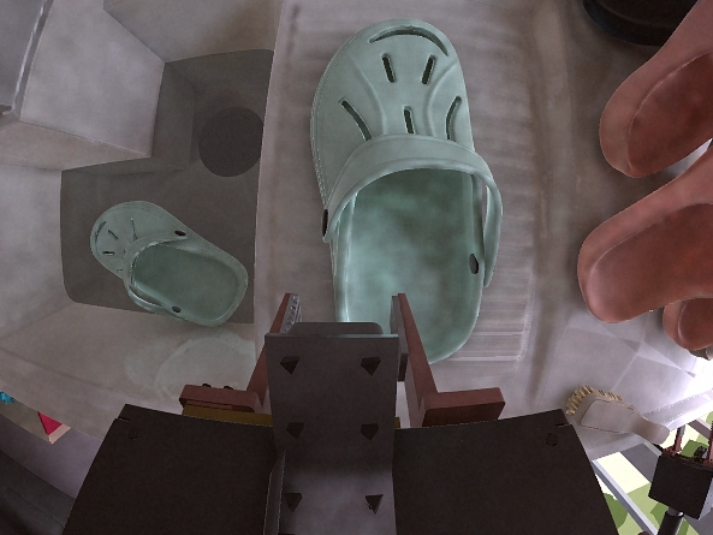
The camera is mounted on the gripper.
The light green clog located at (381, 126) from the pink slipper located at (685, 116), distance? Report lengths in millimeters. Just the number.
264

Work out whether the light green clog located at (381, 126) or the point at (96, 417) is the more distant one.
point at (96, 417)

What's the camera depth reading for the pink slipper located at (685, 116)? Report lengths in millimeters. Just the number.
144

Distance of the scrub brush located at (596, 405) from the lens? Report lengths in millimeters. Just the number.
211

